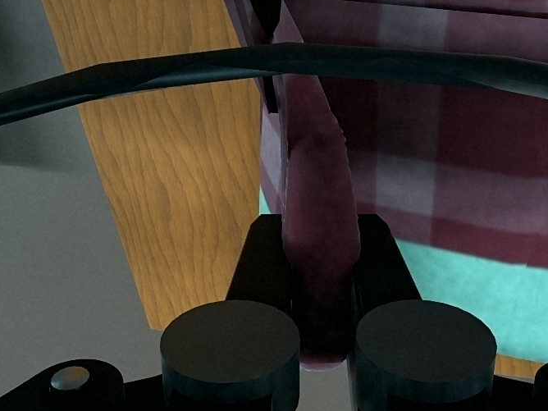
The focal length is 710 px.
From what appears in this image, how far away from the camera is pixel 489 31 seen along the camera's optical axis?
0.136 metres

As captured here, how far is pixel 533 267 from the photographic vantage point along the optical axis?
0.160 meters

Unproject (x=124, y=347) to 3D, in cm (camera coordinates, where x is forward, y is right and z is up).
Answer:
(41.3, -8.5, -8.1)

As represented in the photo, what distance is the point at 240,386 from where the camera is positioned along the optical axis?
84 millimetres

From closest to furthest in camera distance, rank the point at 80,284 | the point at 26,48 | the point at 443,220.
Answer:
the point at 443,220 → the point at 26,48 → the point at 80,284

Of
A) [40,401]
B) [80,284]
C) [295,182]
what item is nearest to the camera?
[40,401]

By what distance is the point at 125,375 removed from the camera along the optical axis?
1.394 ft

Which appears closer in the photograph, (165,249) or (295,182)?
(295,182)

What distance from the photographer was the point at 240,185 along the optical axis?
0.193 meters

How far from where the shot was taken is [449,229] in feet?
0.535

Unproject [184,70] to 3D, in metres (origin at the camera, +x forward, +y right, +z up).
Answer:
(0.072, -0.009, 0.014)

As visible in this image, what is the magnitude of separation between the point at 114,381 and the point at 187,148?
0.113 m

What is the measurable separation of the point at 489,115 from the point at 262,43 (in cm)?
5.0

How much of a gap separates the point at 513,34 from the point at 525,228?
4.4 cm

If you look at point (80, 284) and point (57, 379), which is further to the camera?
point (80, 284)

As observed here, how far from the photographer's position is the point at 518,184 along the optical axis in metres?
0.149

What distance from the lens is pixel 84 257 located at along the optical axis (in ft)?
1.280

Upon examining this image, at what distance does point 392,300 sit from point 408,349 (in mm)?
17

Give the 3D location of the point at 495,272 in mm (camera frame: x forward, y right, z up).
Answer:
(164, 51, -16)

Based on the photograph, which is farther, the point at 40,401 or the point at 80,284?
the point at 80,284

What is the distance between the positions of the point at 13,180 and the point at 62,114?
63 mm

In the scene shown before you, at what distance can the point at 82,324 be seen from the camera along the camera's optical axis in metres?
0.420

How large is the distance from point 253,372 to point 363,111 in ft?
0.279
